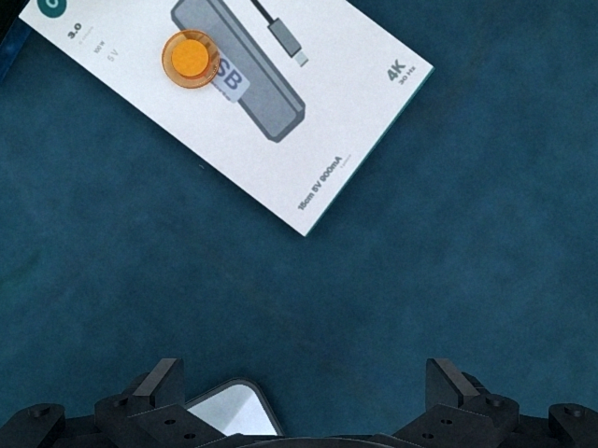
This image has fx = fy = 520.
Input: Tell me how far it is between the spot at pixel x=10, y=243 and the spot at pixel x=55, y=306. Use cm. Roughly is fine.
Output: Around 4cm.
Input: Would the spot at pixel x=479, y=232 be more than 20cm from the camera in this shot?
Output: Yes.
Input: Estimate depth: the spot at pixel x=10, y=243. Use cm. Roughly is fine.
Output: Somewhere near 30cm.
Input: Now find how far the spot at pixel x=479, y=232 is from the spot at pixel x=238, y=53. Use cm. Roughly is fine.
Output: Approximately 16cm.
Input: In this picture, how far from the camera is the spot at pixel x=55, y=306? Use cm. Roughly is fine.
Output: I'd say 30cm.
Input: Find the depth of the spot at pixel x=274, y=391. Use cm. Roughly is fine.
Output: Around 29cm.
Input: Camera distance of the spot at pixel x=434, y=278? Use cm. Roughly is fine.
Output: Looks like 29cm.
